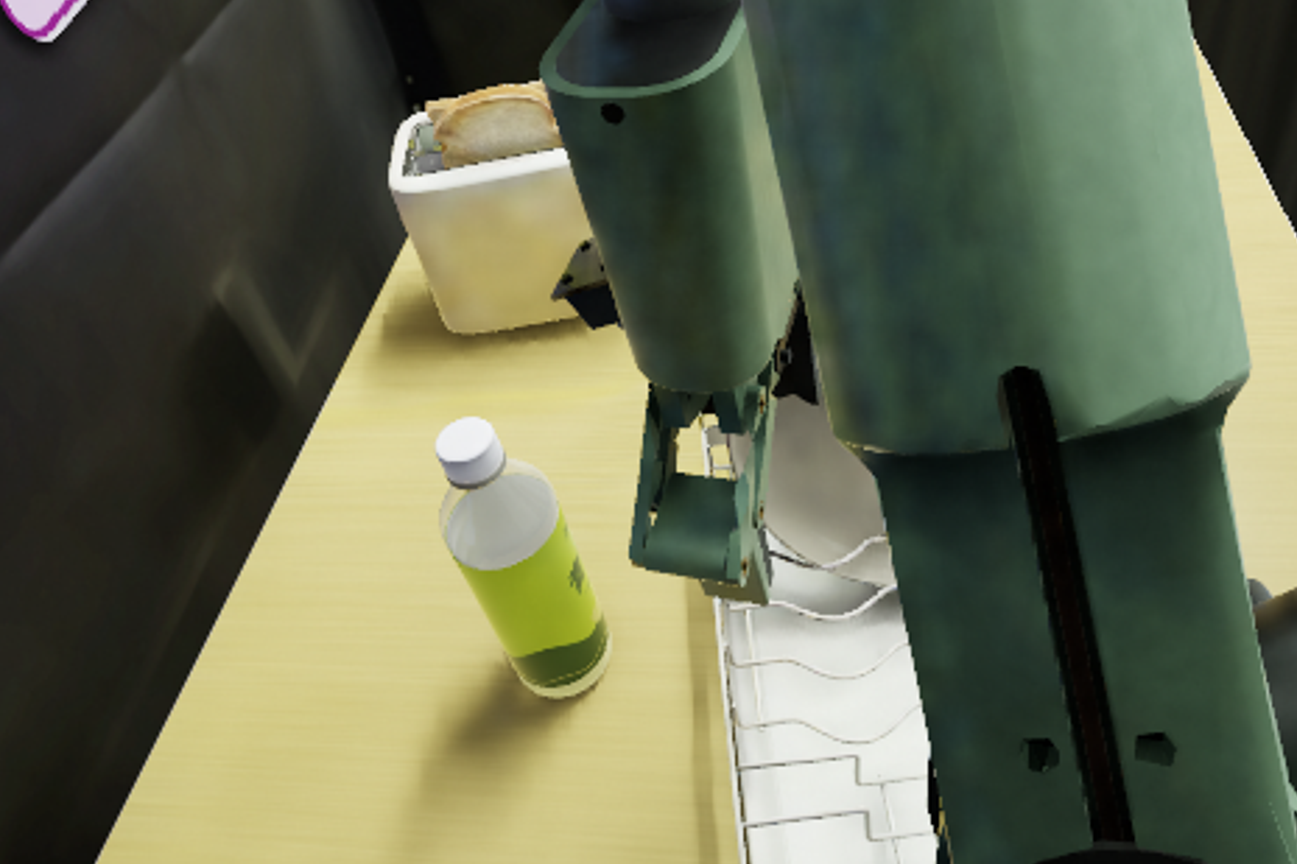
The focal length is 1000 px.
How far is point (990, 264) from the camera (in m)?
0.13
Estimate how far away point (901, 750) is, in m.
0.55
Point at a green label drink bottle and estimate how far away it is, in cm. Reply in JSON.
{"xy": [504, 532], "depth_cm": 50.8}
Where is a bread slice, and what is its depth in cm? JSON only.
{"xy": [518, 127], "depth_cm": 76.2}
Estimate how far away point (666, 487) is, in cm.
29.5
